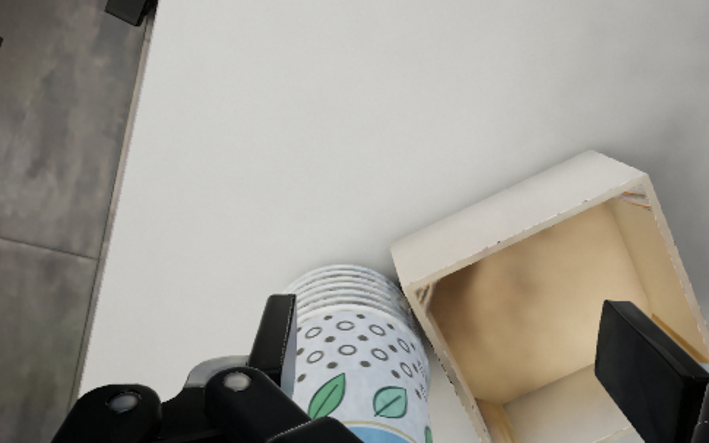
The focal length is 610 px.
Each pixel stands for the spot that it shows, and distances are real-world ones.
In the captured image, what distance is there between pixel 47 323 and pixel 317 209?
114.1cm

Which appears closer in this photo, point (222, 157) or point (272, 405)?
point (272, 405)

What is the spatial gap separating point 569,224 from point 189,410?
0.300 m

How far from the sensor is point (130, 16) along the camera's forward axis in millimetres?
1026

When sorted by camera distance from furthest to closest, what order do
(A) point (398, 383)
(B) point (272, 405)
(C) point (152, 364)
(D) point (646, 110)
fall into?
1. (C) point (152, 364)
2. (D) point (646, 110)
3. (A) point (398, 383)
4. (B) point (272, 405)

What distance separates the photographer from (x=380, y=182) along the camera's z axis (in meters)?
0.356

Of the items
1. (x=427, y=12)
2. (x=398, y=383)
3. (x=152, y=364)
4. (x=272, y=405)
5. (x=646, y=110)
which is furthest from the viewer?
(x=152, y=364)

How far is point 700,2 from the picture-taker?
0.336m

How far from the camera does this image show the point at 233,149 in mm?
345

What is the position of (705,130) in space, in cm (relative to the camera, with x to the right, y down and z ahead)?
(20.6, -5.4, 35.8)

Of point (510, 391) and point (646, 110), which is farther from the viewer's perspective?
point (510, 391)

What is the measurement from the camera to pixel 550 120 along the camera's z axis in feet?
1.151

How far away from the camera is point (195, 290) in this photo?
1.211 ft

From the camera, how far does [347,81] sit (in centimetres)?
33.8

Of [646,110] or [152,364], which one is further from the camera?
[152,364]

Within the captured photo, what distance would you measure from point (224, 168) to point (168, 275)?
0.241 ft

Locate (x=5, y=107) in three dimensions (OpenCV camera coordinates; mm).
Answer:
(-672, -221, 1156)

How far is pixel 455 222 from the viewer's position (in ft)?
1.146

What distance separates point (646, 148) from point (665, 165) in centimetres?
1.7

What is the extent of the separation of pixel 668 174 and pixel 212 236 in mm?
273

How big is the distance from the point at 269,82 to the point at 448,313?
174 millimetres

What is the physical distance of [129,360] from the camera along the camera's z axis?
0.380m

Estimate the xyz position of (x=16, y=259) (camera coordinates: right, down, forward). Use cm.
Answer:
(-68.6, 7.5, 124.7)
